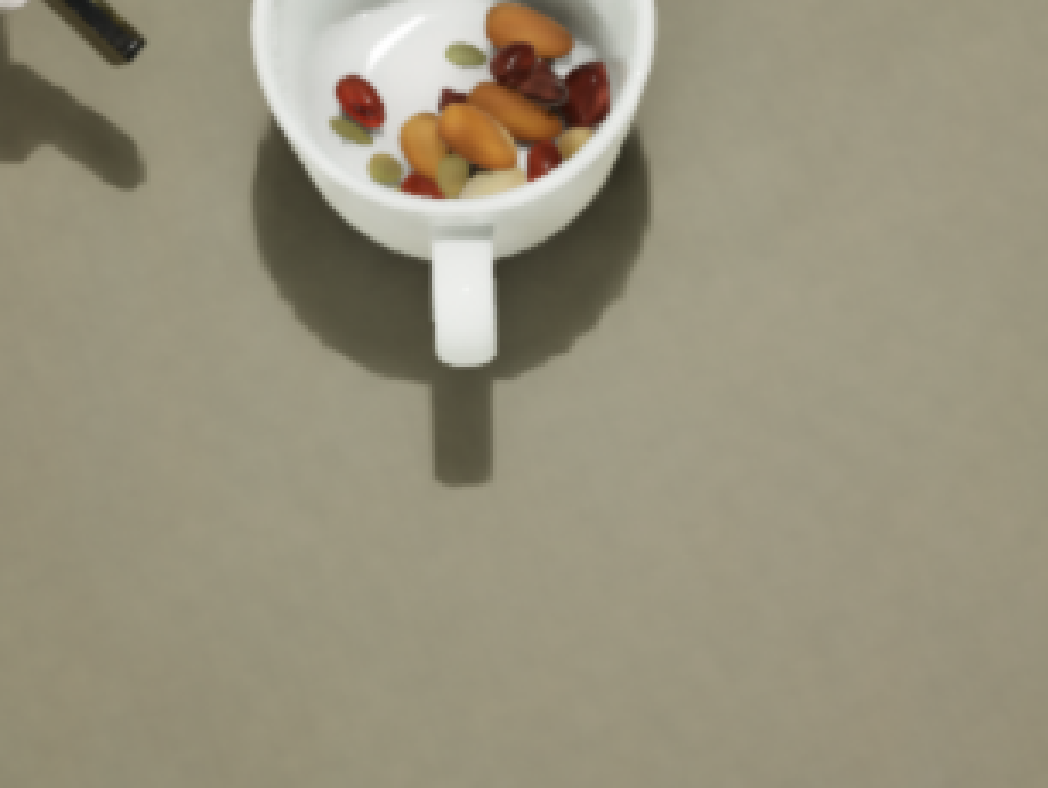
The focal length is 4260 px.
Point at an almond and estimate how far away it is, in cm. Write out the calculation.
Location: (470, 142)
Endpoints: (438, 118), (517, 157)
Span in pixels = √((517 - 438)² + (157 - 118)²) = 88 px
Real span ≈ 2.1 cm
Depth = focal length × real span / span in pixels = 4260 × 2.1 / 88 = 101.7 cm
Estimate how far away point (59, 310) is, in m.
1.011
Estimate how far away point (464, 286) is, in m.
0.939
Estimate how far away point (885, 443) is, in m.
0.993
